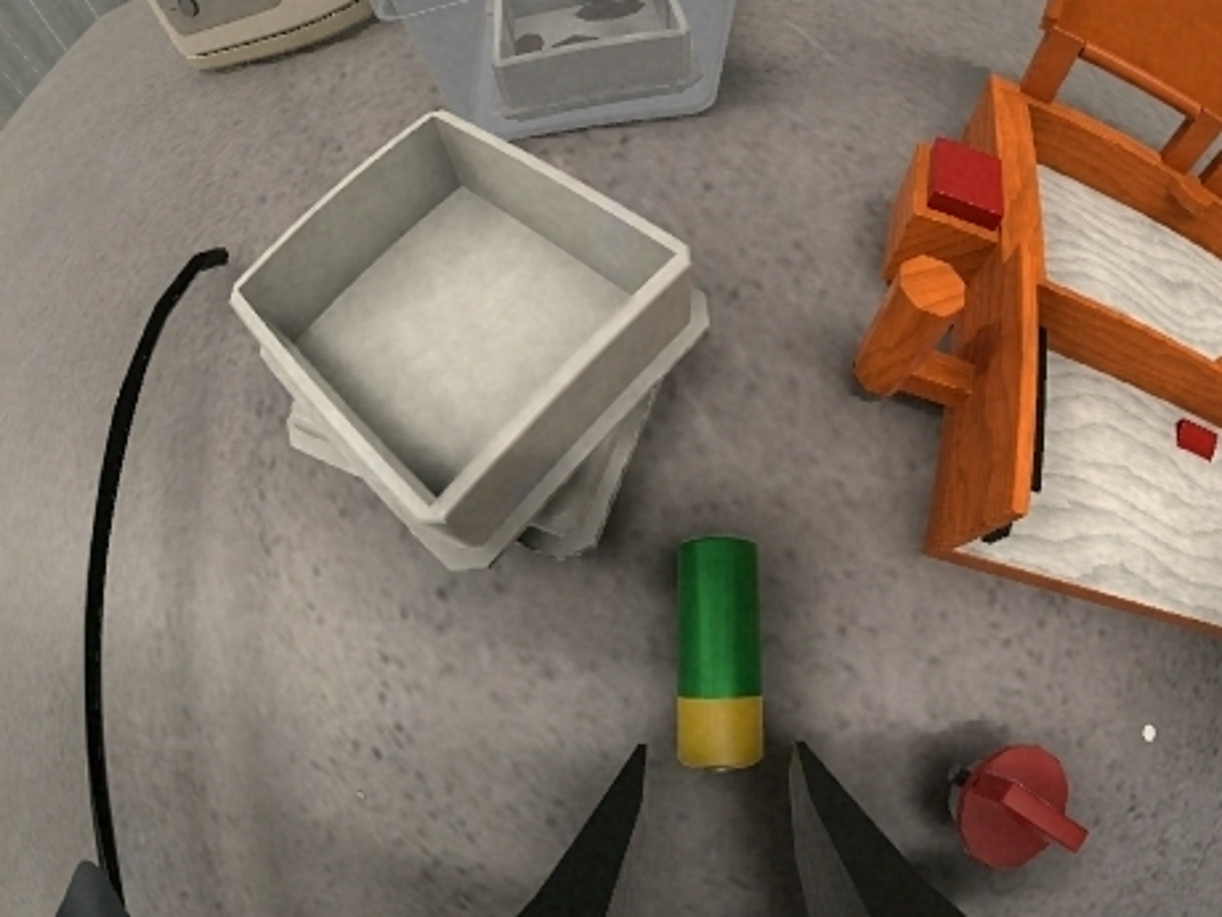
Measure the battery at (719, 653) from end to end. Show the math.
True span ≈ 4.5 cm
Edge pixels: (719, 536), (719, 773)
Apparent span = 773 - 536 = 237 px
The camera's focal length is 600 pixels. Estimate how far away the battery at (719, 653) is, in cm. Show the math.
Depth = focal length × true span / apparent span = 600 × 4.5 / 237 = 11.4 cm
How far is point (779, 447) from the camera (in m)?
0.14
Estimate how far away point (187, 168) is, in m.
0.18
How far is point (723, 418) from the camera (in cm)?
14.0
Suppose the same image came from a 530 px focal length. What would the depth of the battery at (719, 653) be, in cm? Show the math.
Depth = focal length × true span / apparent span = 530 × 4.5 / 237 = 10.1 cm
